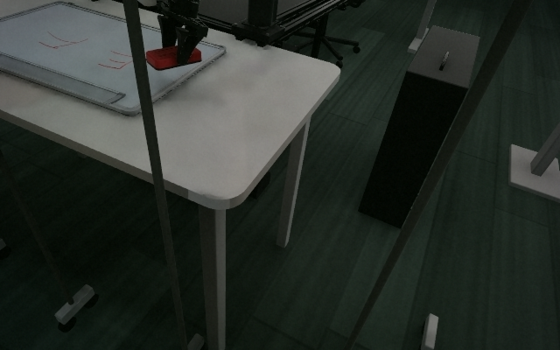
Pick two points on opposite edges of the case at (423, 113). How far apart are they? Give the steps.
True size ≈ 84.2 cm
Edges: (379, 220), (457, 31)
Size in the image = √((457 − 379)² + (220 − 31)²) = 204 px
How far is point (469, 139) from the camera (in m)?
2.21
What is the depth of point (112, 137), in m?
0.69
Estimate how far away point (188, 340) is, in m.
1.16
